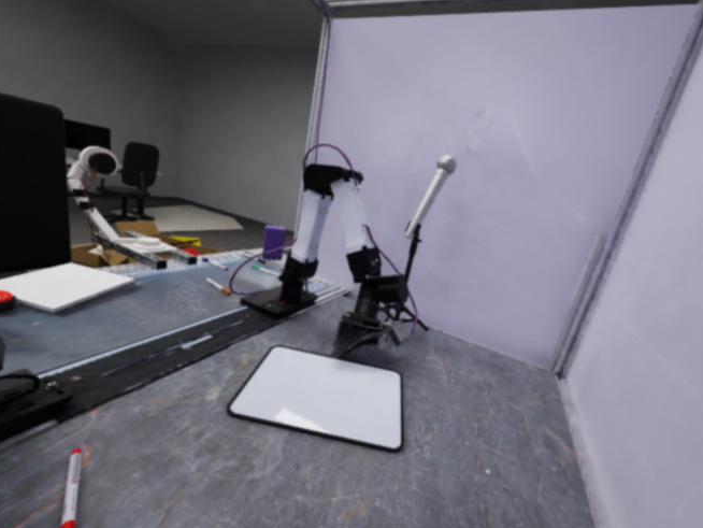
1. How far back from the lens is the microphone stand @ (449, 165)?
80.0 centimeters
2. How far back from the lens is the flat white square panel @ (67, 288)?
80.2 centimeters
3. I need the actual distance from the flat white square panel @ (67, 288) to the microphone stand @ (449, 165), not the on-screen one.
101.8 centimeters
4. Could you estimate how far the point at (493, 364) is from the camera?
80.3 centimeters
